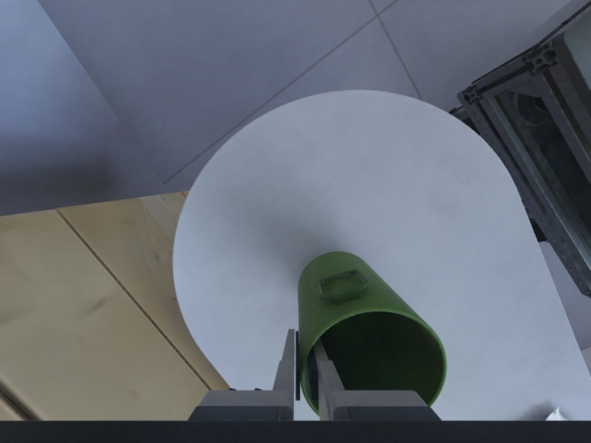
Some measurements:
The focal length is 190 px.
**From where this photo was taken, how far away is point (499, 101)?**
30.9 cm

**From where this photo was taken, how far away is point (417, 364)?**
11.9 cm

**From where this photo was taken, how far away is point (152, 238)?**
29.4 cm

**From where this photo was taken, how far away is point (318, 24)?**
52.5 cm

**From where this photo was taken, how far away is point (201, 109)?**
57.1 cm

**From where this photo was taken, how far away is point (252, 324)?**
23.1 cm

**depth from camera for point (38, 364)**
15.3 cm

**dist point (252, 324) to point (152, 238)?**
20.2 cm

